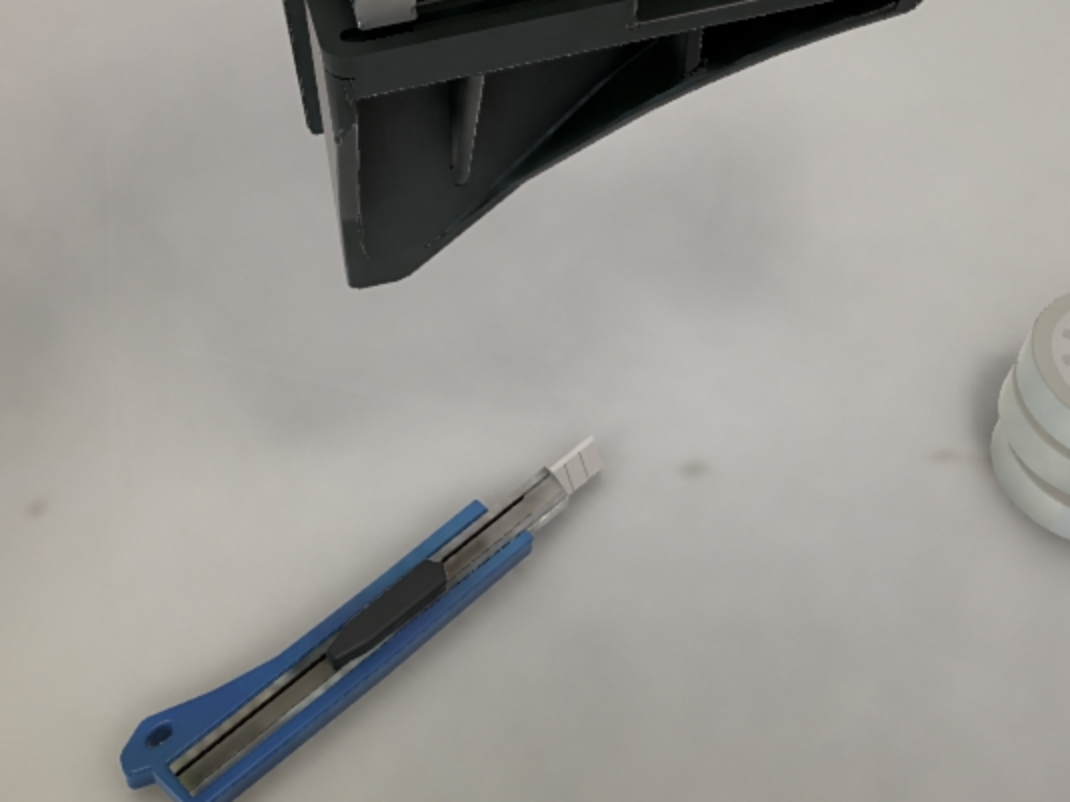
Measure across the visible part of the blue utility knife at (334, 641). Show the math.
Actual size ≈ 14.1 cm
Edge pixels: (158, 784), (589, 436)
Size in the image = √((589 − 158)² + (784 − 436)²) = 554 px
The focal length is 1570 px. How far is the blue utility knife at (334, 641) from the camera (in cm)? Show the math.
Distance = focal length × actual size / size in the image = 1570 × 14.1 / 554 = 40.0 cm
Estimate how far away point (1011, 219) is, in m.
0.468
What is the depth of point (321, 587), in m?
0.393
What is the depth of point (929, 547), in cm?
39.7
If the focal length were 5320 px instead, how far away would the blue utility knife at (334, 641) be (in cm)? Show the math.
Distance = focal length × actual size / size in the image = 5320 × 14.1 / 554 = 135.4 cm
